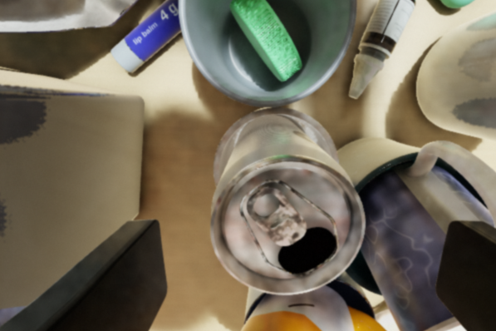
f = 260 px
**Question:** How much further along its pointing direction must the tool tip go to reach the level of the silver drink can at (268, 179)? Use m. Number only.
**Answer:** 0.02

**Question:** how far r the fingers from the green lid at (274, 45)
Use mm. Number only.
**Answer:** 128

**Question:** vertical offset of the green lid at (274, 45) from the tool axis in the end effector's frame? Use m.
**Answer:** up by 0.07

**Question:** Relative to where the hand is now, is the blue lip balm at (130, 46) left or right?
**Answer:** left

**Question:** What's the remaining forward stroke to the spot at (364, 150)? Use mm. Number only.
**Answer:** 134

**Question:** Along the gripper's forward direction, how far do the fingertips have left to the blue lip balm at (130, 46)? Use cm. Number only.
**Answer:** 15

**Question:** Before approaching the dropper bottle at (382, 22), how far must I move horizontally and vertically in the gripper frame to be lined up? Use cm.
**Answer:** right by 7 / up by 9

